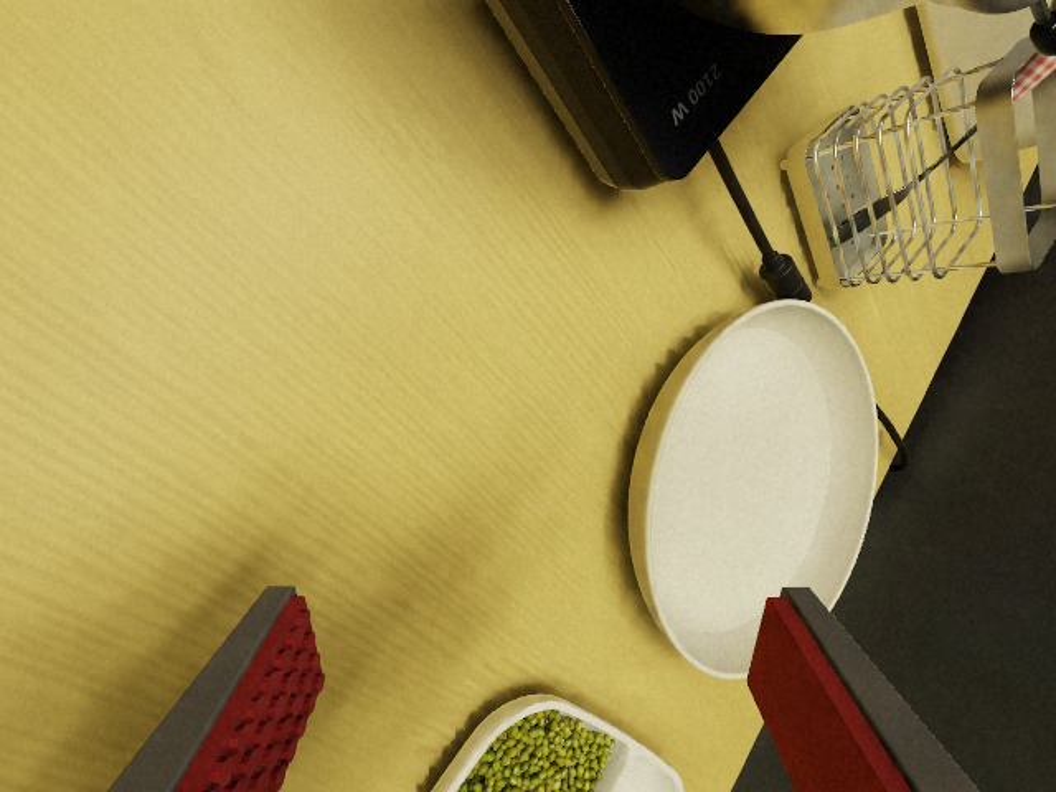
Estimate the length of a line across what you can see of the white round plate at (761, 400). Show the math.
Physical span ≈ 21.1 cm
Opposite edges: (714, 676), (789, 298)
Apparent span = √((789 − 714)² + (676 − 298)²) = 385 px
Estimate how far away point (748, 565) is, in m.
0.307
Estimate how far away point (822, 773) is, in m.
0.067
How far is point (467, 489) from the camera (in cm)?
20.5
